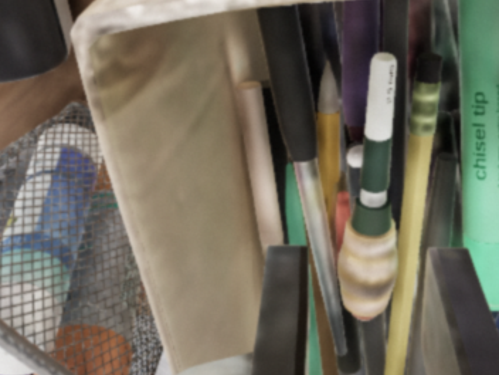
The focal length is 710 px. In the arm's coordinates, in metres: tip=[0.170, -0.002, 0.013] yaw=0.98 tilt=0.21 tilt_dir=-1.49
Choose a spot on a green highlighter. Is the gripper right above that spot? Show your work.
Green highlighter: pixel (479, 58)
Where the gripper would land: (399, 78)
Gap right in the image ≈ 0.021 m
Gap up in the image ≈ 0.005 m
Image right, in the arm's axes = (cos(yaw), sin(yaw)) = (cos(0.98), sin(0.98)) = (0.557, 0.830)
Image up, in the arm's axes = (-sin(yaw), cos(yaw)) = (-0.830, 0.557)
Move = gap right × image right + gap up × image up = 0.021 × (0.557, 0.830) + 0.005 × (-0.830, 0.557) = (0.008, 0.020) m
New position = tip + move = (0.170, -0.002) + (0.008, 0.020) = (0.178, 0.018) m
Length of the move = √(0.008² + 0.020²) = 0.022 m
Lined up (within 0.02 m)? 0.022 ≥ 0.02, so no
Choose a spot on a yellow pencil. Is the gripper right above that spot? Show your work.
Yellow pencil: pixel (418, 124)
Where the gripper would land: (399, 78)
Gap right in the image ≈ 0.006 m
Gap up in the image ≈ -0.013 m
Image right, in the arm's axes = (cos(yaw), sin(yaw)) = (cos(0.98), sin(0.98)) = (0.557, 0.830)
Image up, in the arm's axes = (-sin(yaw), cos(yaw)) = (-0.830, 0.557)
Move = gap right × image right + gap up × image up = 0.006 × (0.557, 0.830) + (-0.013) × (-0.830, 0.557) = (0.014, -0.002) m
New position = tip + move = (0.170, -0.002) + (0.014, -0.002) = (0.184, -0.004) m
Length of the move = √(0.014² + (-0.002)²) = 0.014 m
Lined up (within 0.02 m)? 0.014 < 0.02, so yes
